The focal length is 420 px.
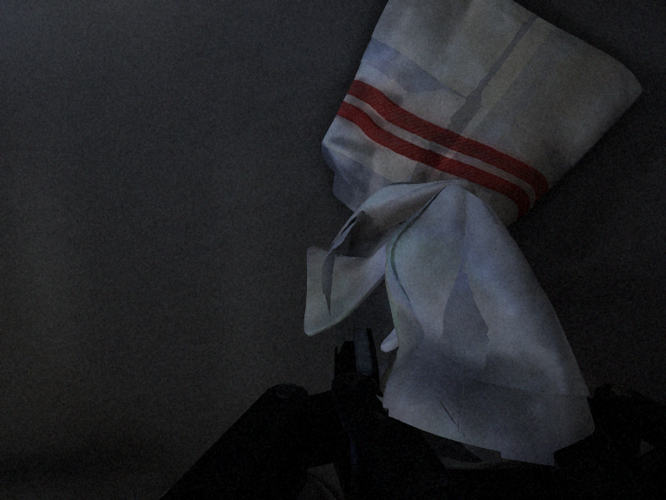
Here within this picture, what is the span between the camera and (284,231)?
270 millimetres

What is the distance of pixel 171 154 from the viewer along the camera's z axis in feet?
0.823

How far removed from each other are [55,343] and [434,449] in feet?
0.973

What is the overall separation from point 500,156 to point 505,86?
0.114 feet

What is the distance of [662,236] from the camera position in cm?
27.8

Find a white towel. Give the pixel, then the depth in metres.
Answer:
(452, 288), 0.091 metres

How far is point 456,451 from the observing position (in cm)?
9.4

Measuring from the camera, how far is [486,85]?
21.3cm

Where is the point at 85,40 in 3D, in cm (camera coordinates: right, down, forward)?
(-13.4, -11.3, 22.8)

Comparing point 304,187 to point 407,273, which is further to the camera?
point 304,187

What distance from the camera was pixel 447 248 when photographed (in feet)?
0.300

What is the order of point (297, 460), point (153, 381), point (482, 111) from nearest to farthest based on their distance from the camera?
point (297, 460) → point (482, 111) → point (153, 381)

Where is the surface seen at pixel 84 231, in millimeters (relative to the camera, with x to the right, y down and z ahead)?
(-157, -12, 267)

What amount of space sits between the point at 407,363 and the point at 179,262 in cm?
21.6

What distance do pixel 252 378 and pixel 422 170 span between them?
0.195 m

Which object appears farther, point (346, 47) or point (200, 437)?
point (200, 437)

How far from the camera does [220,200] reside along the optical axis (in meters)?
0.262

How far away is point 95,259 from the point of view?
0.274 meters
